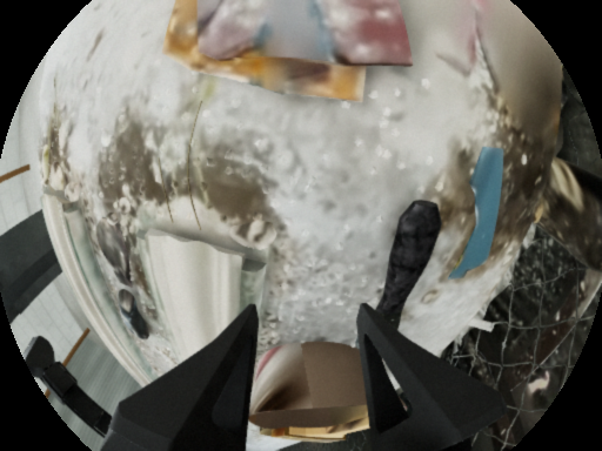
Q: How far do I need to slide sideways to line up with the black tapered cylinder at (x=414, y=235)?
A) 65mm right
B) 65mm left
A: A
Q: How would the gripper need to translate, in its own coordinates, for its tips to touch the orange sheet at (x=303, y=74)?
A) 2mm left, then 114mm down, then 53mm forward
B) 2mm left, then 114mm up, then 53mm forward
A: B
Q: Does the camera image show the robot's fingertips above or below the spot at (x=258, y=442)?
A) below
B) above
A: B
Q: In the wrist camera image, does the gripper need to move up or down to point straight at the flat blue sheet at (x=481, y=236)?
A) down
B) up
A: B
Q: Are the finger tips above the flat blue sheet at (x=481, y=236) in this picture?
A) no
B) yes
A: A
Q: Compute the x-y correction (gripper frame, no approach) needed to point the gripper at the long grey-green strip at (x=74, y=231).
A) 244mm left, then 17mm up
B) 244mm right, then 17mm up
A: A
